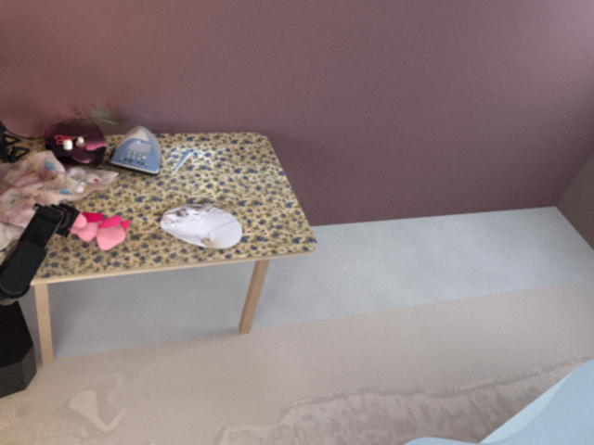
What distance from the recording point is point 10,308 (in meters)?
2.51

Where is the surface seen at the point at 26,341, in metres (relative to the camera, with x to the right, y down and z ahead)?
(-1.078, 0.475, 2.414)

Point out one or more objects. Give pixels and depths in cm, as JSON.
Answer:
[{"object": "dark maroon bag", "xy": [87, 161], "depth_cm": 244.7}, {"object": "pink plush toy", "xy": [109, 237], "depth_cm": 215.7}]

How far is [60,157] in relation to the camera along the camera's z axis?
2440 mm

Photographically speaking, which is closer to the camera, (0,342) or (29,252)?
(29,252)

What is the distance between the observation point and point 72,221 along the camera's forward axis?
208.6 cm

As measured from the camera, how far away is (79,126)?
8.288 feet

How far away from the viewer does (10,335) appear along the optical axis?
2.42 meters

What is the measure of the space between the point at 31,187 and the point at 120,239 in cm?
44.6

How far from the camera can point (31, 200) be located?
2.24 metres

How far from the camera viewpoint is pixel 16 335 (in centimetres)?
242.5

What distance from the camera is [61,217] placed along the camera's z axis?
1.93 m

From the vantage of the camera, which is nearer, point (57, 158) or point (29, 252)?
point (29, 252)

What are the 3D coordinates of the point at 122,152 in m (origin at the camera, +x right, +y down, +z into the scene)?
(-0.731, -0.293, 2.531)

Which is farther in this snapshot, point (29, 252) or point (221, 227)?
point (221, 227)

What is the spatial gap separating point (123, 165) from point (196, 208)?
0.37 meters

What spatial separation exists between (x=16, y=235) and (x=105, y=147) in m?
0.54

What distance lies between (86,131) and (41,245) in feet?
2.65
